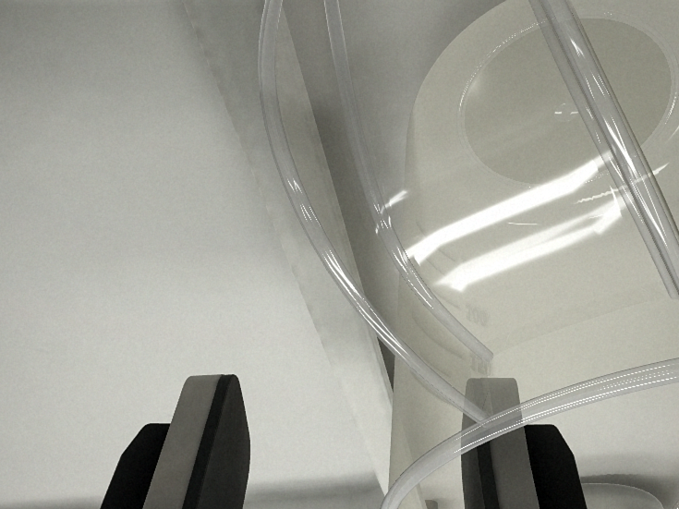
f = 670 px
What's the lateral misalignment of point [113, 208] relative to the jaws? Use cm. 5.9 centimeters left.
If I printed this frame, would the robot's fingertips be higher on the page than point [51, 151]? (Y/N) N.
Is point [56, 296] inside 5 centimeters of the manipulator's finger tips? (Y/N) N.
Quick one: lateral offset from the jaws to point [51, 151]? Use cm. 6.6 centimeters left.
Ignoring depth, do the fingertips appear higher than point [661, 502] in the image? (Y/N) Y.
